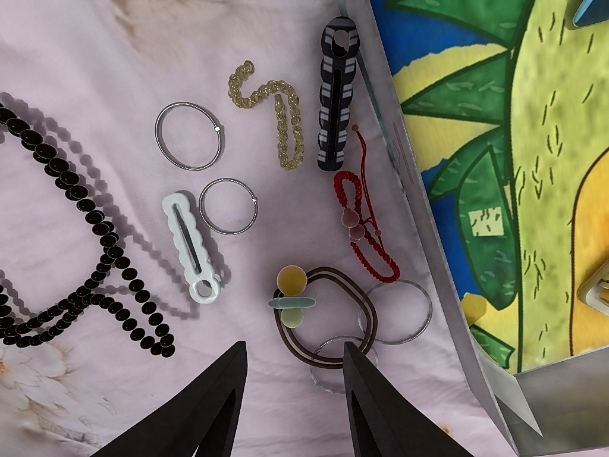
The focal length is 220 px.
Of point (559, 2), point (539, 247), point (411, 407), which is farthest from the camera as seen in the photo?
point (539, 247)

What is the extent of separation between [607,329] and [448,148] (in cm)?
14.6

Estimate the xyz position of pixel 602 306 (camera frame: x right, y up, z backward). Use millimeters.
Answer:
(156, -41, -114)

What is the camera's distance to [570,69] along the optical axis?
94mm

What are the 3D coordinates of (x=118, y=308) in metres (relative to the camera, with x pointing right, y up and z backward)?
(-0.097, -0.041, -0.113)

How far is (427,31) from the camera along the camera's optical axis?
9.2cm

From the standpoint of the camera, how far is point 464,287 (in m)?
0.12

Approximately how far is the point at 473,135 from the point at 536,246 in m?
0.07

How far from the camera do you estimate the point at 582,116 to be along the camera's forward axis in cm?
9.9

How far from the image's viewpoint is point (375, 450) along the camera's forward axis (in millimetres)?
62

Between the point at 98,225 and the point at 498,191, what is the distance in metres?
0.19

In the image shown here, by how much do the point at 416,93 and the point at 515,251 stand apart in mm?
96

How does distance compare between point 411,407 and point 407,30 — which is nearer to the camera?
point 411,407

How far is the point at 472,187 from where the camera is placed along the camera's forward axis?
0.352 ft

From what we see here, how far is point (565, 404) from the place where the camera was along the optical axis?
0.12m

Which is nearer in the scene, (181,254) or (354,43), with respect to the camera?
(354,43)

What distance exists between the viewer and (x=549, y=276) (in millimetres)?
118
